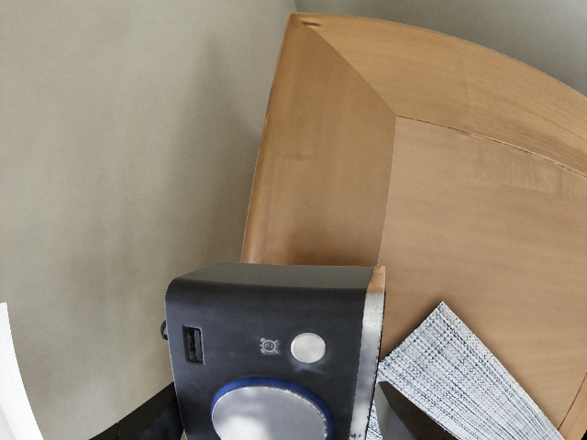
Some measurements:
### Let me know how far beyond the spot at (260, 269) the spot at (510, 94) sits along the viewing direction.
2.7 cm farther.

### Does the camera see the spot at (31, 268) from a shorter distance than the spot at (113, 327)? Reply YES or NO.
YES

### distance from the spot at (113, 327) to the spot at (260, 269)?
The distance is about 12.6 cm.

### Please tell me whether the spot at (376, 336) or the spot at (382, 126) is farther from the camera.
The more distant is the spot at (382, 126).

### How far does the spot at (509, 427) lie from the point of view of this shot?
Roughly 13.2 cm from the viewpoint.

